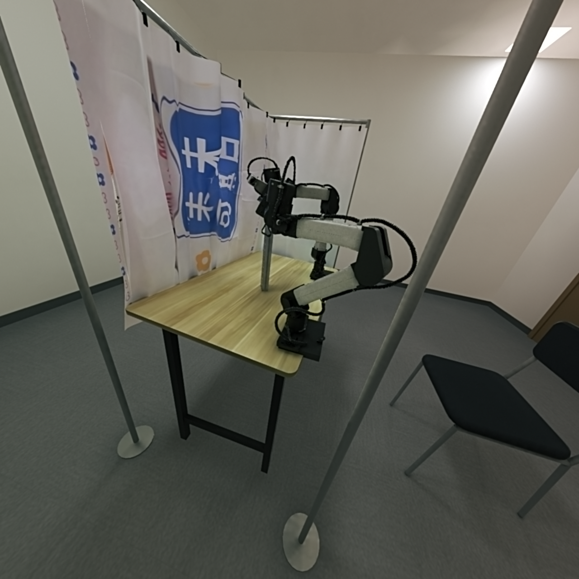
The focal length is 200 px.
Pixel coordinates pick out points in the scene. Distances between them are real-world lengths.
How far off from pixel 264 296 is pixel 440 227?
0.71 meters

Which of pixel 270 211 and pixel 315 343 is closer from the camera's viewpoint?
pixel 270 211

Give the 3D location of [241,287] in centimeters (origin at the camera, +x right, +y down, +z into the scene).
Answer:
(-22.8, -1.0, 94.0)

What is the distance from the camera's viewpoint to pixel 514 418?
32.24 inches

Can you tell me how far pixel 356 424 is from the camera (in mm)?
423

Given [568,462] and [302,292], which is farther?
[568,462]

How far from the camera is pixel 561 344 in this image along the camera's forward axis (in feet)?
2.85

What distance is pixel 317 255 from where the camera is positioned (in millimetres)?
1134

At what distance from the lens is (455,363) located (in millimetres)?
1079

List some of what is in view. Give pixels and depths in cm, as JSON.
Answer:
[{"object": "silver aluminium post", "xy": [267, 252], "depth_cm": 85.4}, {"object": "chair", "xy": [482, 403], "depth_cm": 86.5}]

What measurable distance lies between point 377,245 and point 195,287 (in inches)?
30.21

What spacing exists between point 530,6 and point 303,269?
1131 millimetres

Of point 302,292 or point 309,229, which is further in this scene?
point 302,292

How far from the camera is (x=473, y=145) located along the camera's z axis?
217 millimetres

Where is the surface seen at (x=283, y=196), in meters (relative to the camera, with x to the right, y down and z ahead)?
(-0.017, -0.252, 0.538)

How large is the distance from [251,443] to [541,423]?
1.21 m

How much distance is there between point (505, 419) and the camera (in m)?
0.81

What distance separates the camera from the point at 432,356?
111.1cm
